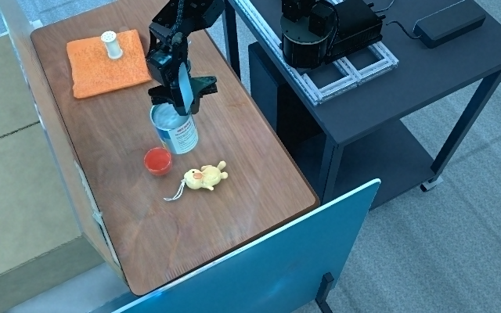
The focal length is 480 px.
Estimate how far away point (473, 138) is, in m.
1.657
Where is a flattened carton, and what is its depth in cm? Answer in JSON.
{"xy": [62, 145], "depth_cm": 76.0}
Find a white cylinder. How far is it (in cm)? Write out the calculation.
Position in the image: (112, 42)
Edges: (106, 31), (118, 58)
Apparent span = √((118 - 106)² + (58 - 31)²) = 30 px
True span ≈ 5.6 cm
Distance = focal length · true span / apparent span = 480 · 5.6 / 30 = 89.6 cm
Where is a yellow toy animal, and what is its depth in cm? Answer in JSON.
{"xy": [209, 173], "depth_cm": 79.7}
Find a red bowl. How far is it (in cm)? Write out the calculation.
Position in the image: (155, 163)
Edges: (144, 161), (172, 161)
Apparent span = 172 - 144 = 28 px
True span ≈ 4.9 cm
Distance = focal length · true span / apparent span = 480 · 4.9 / 28 = 84.0 cm
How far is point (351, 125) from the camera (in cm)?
90.1
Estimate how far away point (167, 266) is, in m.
0.750
